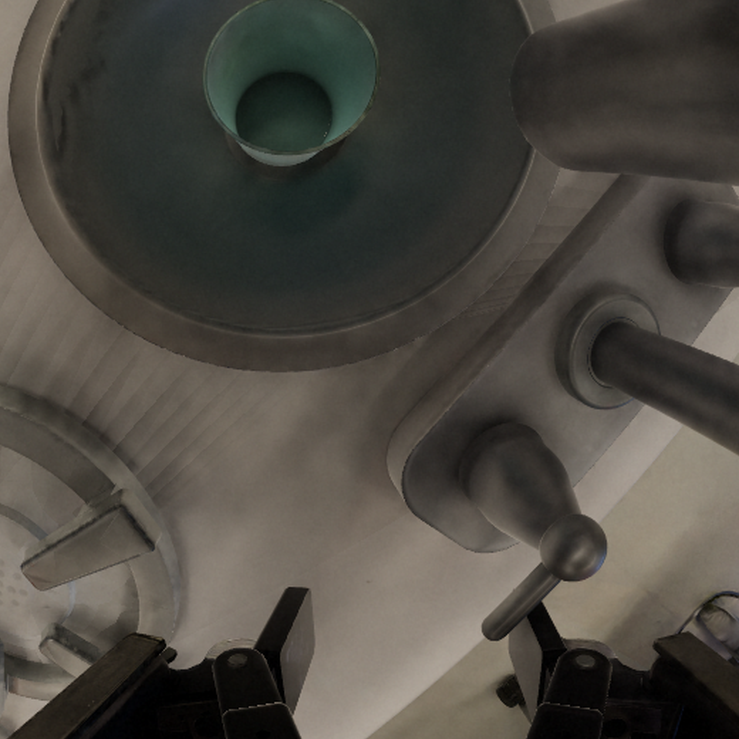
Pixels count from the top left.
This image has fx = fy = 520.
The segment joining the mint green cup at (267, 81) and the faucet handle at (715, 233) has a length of 16.3 cm.
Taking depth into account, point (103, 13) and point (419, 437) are 16.5 cm apart.
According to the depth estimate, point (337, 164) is 19.3 cm from the camera.
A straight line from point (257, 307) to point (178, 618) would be 11.5 cm long.
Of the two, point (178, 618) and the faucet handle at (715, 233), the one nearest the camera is the faucet handle at (715, 233).
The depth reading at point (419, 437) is 14.9 cm.
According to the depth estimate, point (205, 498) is 15.6 cm from the camera.
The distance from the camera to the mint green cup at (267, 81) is 17.7 cm.
